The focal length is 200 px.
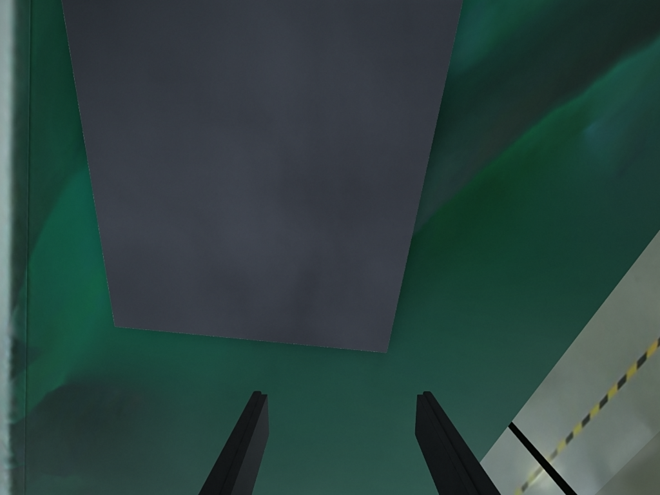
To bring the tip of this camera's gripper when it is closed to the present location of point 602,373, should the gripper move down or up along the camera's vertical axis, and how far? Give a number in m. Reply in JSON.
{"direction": "down", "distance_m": 0.607}

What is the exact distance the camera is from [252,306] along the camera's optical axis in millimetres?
132

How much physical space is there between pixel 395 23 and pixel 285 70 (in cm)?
5.8

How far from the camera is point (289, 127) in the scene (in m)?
0.106

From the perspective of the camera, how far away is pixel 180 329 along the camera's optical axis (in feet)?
0.445

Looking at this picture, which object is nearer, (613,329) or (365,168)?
(365,168)

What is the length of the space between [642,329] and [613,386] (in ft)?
1.189

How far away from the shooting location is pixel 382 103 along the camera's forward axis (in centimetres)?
10.4

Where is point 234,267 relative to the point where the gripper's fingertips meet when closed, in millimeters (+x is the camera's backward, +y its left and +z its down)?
(-29, 67, -68)

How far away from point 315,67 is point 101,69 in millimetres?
108

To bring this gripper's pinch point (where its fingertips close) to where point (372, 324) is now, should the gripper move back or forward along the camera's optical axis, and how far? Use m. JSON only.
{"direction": "forward", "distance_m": 0.039}

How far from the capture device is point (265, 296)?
13.0 centimetres

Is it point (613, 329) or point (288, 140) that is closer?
point (288, 140)

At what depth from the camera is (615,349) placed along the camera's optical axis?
104.0 centimetres

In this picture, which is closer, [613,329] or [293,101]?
[293,101]

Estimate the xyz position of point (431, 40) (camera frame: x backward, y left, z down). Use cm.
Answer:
(-9.8, -5.0, -10.2)

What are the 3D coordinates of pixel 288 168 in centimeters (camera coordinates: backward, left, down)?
(-11.1, 2.3, -4.5)

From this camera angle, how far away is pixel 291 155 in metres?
0.110

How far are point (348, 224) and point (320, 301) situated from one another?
54 millimetres

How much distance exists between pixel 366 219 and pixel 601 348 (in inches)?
69.56

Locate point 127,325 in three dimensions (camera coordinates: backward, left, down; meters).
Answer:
(-0.135, 0.139, 0.054)

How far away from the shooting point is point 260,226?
0.119 m

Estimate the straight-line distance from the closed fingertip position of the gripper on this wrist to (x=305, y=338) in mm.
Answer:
50

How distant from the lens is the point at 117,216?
0.385 feet

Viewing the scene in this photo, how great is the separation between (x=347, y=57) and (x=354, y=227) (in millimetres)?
86
